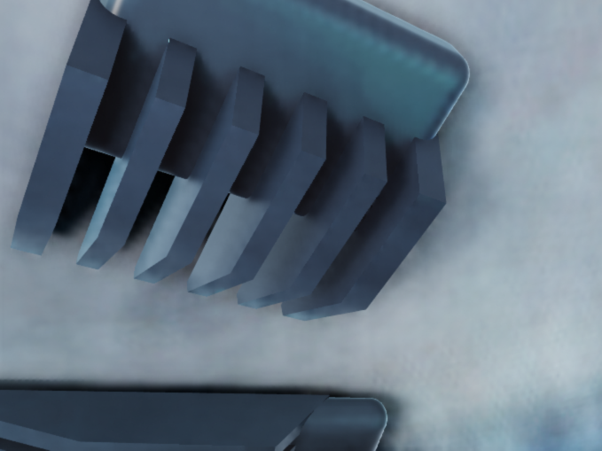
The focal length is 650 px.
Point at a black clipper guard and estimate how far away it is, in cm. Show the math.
Position in the image: (156, 50)
Edge pixels: (62, 78), (443, 173)
Apparent span = sqrt((443 - 62)**2 + (173 - 78)**2) = 393 px
Physical span ~ 3.6 cm
Depth = focal length * physical span / apparent span = 650 * 3.6 / 393 = 6.0 cm
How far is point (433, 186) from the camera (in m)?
0.064
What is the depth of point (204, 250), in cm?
7.7
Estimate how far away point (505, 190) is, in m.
0.085
